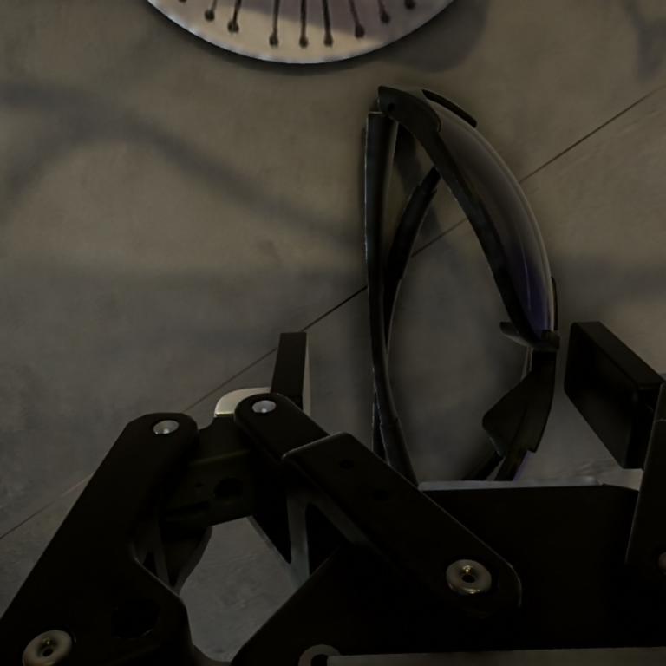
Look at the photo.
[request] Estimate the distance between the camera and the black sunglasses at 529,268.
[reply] Looking through the camera, the black sunglasses at 529,268 are about 132 mm away.
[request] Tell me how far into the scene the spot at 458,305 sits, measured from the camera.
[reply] In camera coordinates, the spot at 458,305 has a depth of 171 mm.
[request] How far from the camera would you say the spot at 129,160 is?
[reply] The camera is separated from the spot at 129,160 by 156 mm.
